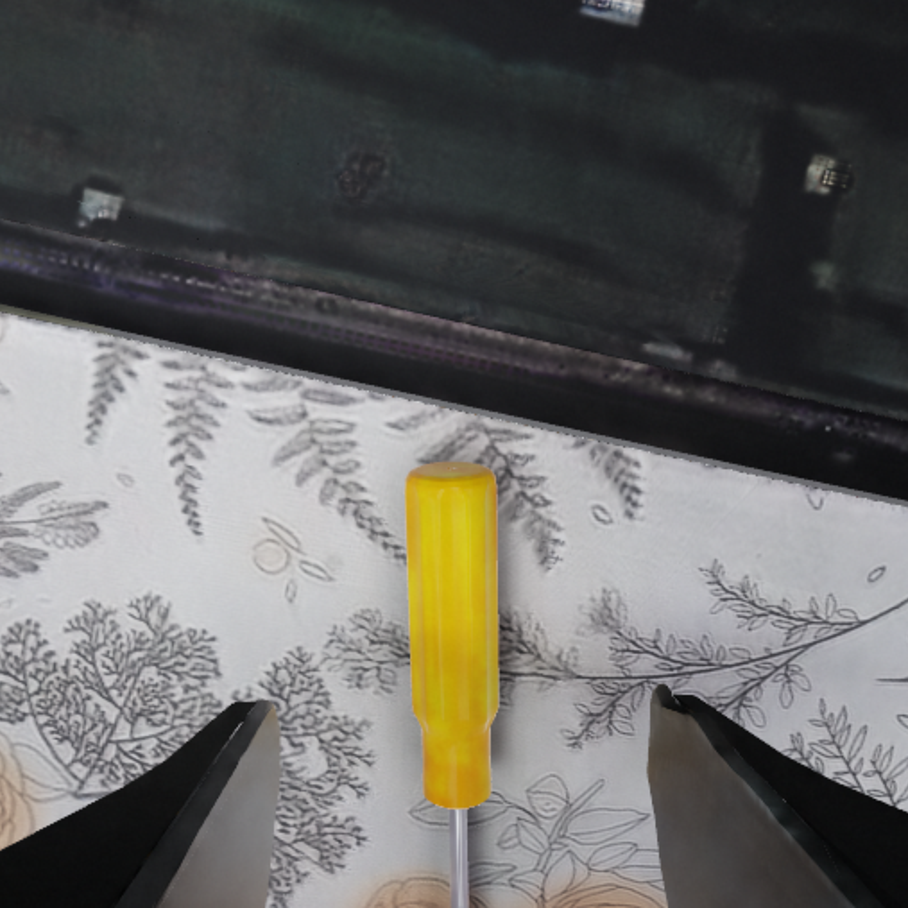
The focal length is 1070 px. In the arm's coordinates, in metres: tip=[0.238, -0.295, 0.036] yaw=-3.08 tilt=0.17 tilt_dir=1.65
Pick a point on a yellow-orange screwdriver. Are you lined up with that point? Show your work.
Yellow-orange screwdriver: at (455, 570)
Going straight down, the gripper lands at: (443, 605)
Error right in the picture ≈ 0.002 m
Error up in the picture ≈ 0.007 m
Picture right, in the arm's axes = (cos(yaw), sin(yaw)) = (cos(-3.08), sin(-3.08)) = (-0.998, -0.062)
Picture up, in the arm's axes = (-sin(yaw), cos(yaw)) = (0.062, -0.998)
Move = error right · picture right + error up · picture up = 0.002 · (-0.998, -0.062) + 0.007 · (0.062, -0.998) = (-0.002, -0.007) m
Goal = tip + move = (0.238, -0.295) + (-0.002, -0.007) = (0.236, -0.302) m
Length of the move = √((-0.002)² + (-0.007)²) = 0.007 m
Lined up (within 0.02 m)? 0.007 < 0.02, so yes
